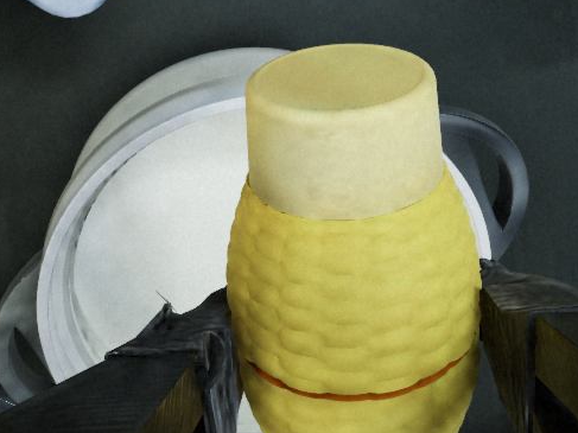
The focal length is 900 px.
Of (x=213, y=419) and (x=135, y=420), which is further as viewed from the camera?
(x=213, y=419)

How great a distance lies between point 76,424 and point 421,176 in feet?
0.17

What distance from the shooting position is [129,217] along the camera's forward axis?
0.28m

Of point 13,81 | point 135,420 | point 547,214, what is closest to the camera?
point 135,420

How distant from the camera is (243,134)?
0.27 metres

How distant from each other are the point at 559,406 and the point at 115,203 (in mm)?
182

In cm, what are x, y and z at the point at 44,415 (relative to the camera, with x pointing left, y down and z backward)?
(2.6, 2.1, -9.8)

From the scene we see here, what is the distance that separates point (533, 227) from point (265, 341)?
0.21 metres

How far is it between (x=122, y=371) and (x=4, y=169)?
174 mm

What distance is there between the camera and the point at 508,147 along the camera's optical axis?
0.785ft

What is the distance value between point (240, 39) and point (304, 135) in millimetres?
159

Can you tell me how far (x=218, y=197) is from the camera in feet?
0.93

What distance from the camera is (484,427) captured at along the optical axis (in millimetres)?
353

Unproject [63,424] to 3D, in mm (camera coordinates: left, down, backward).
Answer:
(23, 21, -95)

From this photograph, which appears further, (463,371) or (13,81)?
(13,81)

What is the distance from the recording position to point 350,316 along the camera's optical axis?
118 mm

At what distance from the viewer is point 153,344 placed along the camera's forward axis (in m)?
0.12

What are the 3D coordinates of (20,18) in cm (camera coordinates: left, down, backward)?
(7.3, -5.4, -25.1)

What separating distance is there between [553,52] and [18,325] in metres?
0.18

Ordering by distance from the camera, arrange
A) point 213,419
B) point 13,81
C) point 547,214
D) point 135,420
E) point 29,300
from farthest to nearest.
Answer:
point 547,214, point 13,81, point 29,300, point 213,419, point 135,420

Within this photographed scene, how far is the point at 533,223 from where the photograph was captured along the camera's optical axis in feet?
1.02

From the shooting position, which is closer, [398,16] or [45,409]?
[45,409]

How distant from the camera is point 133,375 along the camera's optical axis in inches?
4.34
